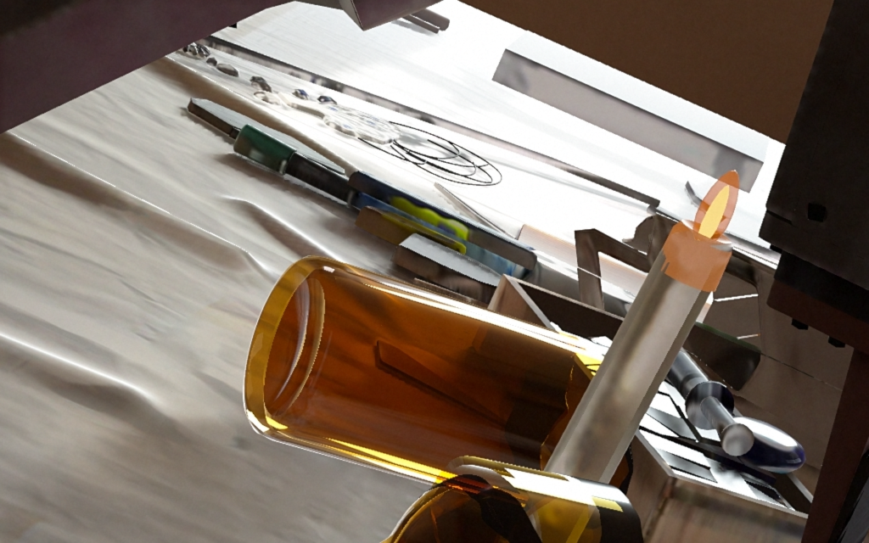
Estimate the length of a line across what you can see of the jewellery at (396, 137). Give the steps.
True span ≈ 18.1 cm
Edges: (252, 76), (499, 182)
Apparent span = sqrt((499 - 252)^2 + (182 - 76)^2) = 269 px
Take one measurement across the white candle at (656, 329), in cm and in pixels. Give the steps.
True span ≈ 2.3 cm
Edges: (626, 314), (683, 344)
Apparent span = sqrt((683 - 626)^2 + (344 - 314)^2) = 64 px
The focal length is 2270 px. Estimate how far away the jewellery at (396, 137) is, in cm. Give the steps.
Distance from the camera = focal length * true span / apparent span = 2270 * 18.1 / 269 = 152.7 cm
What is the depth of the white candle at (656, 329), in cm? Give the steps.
Distance from the camera = focal length * true span / apparent span = 2270 * 2.3 / 64 = 81.6 cm
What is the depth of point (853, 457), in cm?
45.0
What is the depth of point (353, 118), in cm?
153.2
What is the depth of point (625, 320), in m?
0.824
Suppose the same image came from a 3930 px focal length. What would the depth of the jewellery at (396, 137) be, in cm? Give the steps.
Distance from the camera = focal length * true span / apparent span = 3930 * 18.1 / 269 = 264.4 cm
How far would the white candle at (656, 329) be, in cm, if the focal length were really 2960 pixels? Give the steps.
Distance from the camera = focal length * true span / apparent span = 2960 * 2.3 / 64 = 106.4 cm
